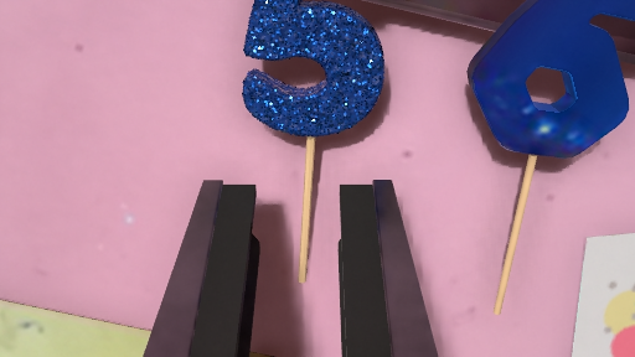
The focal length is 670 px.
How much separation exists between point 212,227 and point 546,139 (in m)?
0.081

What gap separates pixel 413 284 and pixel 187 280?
42 mm

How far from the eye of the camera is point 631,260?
186 mm

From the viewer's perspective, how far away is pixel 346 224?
14.1 cm

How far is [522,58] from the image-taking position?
154mm

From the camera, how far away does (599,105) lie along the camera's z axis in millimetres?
157

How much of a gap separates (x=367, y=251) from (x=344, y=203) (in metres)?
0.016

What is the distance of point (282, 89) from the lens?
6.45 inches

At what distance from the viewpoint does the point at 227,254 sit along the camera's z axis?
13.4 cm

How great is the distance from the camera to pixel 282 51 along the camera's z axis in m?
0.157

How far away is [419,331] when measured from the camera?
11.7 centimetres

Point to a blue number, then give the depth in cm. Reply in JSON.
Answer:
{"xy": [592, 78], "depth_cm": 15.5}

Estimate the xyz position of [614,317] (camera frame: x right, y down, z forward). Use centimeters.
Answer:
(8.3, 3.9, 18.8)

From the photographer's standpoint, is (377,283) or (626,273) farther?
(626,273)

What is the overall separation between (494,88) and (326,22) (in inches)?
1.64

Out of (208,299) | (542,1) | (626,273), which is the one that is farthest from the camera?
(626,273)

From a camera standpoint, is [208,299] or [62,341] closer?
[208,299]

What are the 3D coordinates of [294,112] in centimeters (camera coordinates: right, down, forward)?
(-0.6, -1.6, 16.3)
